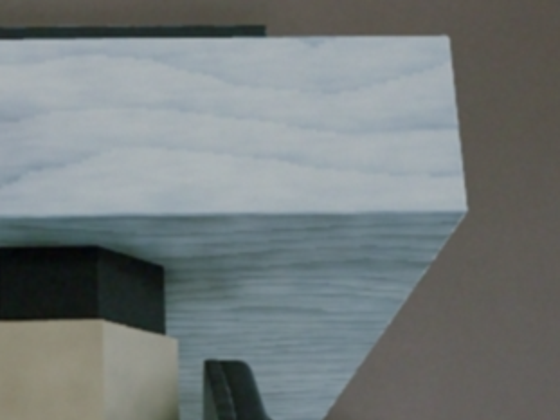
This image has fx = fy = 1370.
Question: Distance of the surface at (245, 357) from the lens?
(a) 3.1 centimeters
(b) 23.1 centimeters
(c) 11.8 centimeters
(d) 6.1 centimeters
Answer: b

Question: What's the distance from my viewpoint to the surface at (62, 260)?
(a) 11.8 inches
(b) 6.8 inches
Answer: b

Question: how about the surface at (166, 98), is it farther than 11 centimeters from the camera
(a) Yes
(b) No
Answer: a

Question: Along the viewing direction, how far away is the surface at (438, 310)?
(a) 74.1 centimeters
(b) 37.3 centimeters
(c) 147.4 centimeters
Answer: b

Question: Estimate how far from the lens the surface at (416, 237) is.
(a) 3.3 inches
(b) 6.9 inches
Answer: b

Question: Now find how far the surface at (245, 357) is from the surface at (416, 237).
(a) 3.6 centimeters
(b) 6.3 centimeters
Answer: b

